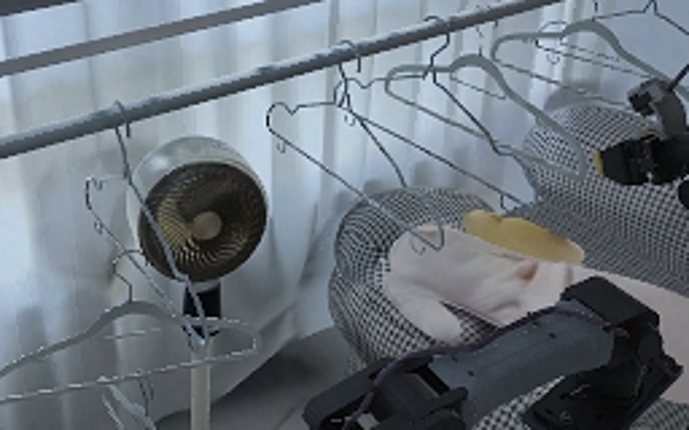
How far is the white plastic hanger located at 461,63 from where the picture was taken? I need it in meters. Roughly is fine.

1.4

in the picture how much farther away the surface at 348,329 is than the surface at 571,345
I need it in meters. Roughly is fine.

1.2

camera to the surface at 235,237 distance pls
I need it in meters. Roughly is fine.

1.6

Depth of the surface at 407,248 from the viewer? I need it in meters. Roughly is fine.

2.0

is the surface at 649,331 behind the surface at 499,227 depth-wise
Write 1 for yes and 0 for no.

0

